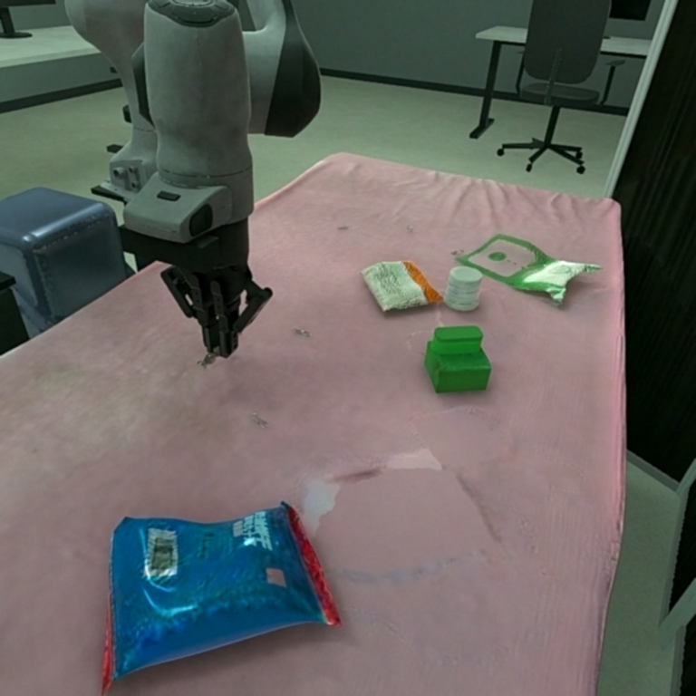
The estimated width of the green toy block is 80 mm.
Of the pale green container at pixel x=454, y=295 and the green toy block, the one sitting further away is the pale green container.
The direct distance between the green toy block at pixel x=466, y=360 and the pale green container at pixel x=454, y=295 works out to 186 mm.
